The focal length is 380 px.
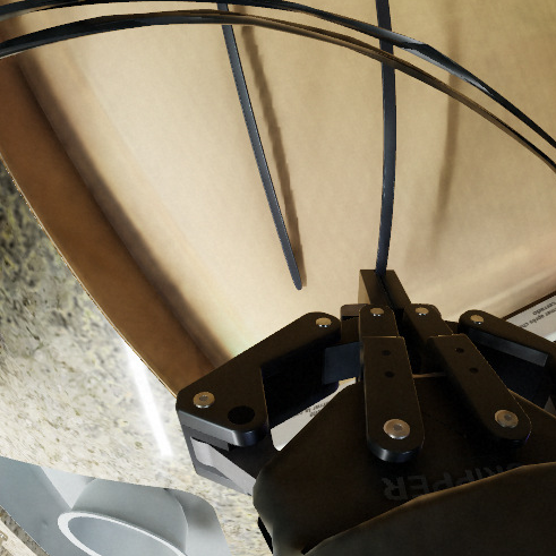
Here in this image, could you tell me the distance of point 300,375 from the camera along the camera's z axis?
0.112 metres

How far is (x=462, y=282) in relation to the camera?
199 millimetres

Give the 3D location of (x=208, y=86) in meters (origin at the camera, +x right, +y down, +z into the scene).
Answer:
(-0.034, -0.090, 0.164)

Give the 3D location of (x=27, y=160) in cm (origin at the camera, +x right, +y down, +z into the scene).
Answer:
(-12.3, -5.9, 15.5)

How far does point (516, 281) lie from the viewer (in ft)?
0.642

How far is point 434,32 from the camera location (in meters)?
0.144

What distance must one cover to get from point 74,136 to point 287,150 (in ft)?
0.374

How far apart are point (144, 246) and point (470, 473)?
187mm

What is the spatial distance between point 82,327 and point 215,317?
9.6 centimetres

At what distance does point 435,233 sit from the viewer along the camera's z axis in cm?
18.8

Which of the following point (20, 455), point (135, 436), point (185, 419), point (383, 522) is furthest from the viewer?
point (20, 455)

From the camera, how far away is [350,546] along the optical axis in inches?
1.56

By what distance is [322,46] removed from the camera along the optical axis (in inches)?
6.03

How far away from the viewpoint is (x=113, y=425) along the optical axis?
0.889 feet

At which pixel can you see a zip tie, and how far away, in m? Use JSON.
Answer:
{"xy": [391, 73], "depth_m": 0.116}

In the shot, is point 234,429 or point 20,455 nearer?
point 234,429

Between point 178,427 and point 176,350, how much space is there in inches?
3.64

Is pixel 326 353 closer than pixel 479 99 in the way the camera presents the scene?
Yes
